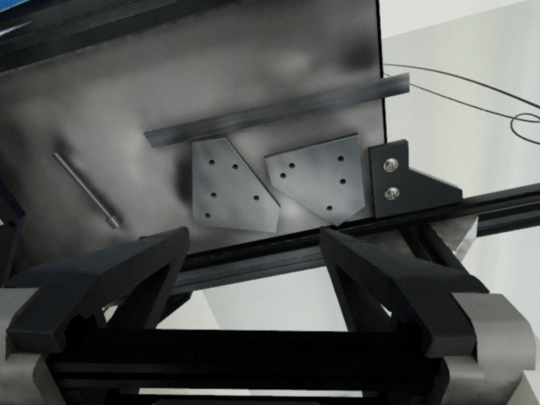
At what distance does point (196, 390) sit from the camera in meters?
1.596

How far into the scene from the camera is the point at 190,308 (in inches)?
51.58

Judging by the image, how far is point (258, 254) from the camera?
22.3 cm

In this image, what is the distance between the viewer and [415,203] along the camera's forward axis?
22.1 centimetres

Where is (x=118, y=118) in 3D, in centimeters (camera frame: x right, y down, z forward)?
(-9.2, -5.1, 19.3)

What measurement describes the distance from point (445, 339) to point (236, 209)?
0.527ft

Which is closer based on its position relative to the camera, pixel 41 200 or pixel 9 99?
pixel 9 99

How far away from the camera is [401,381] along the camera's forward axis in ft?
0.267

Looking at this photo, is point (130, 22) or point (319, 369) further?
point (130, 22)

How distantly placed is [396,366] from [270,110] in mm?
148

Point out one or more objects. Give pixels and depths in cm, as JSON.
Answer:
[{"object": "plate", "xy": [224, 176], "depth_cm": 20.7}, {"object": "flat bar", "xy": [307, 103], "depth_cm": 18.7}, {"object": "thin metal rod", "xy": [114, 219], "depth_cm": 22.0}]

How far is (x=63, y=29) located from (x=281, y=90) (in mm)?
115

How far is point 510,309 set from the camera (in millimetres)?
81

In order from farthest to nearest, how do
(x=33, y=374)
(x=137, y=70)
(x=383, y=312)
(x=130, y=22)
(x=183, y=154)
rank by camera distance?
(x=183, y=154), (x=137, y=70), (x=130, y=22), (x=383, y=312), (x=33, y=374)

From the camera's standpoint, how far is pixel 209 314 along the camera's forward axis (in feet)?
4.361

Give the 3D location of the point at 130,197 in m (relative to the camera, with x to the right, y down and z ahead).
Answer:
(-0.097, -0.004, 0.221)

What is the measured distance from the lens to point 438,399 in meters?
0.080

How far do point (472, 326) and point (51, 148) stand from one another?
0.234 meters
